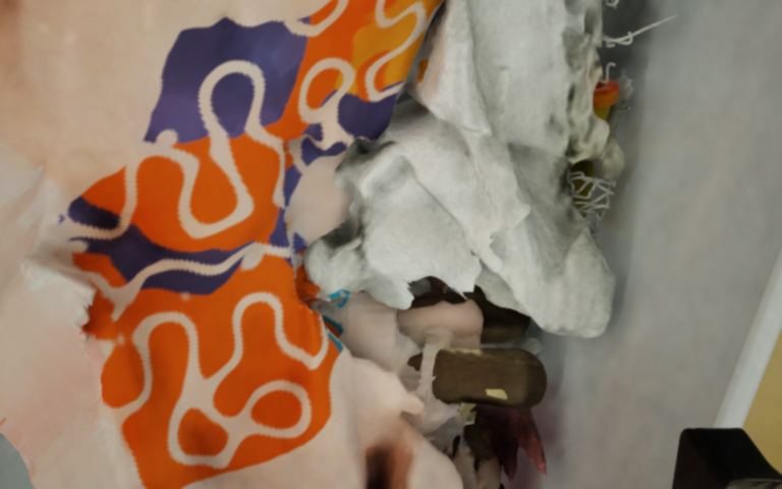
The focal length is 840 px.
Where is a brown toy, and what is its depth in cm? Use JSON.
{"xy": [525, 380], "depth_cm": 31.4}
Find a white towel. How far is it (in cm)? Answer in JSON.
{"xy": [473, 84], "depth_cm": 25.0}
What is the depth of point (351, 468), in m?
0.272
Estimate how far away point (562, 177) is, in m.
0.284
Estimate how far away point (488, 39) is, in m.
0.259
